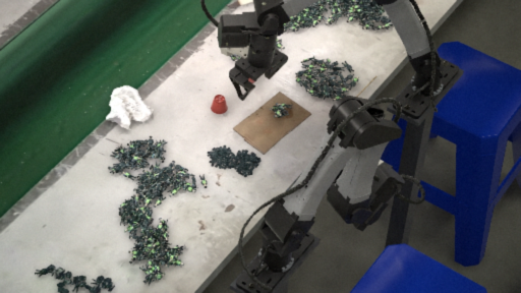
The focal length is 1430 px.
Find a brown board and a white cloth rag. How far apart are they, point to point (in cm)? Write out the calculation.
Brown board: pixel (262, 132), depth ≈ 319.2 cm
White cloth rag: pixel (120, 113), depth ≈ 318.0 cm
Offset in the image plane ≈ 31.8 cm
Depth offset = 319.2 - 318.0 = 1.2 cm
Total distance = √(offset in the image plane² + depth offset²) = √(31.8² + 1.2²) = 31.8 cm
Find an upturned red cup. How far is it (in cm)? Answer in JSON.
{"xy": [219, 108], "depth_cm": 321.7}
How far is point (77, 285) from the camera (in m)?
2.888
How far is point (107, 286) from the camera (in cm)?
289.3
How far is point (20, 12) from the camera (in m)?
3.417
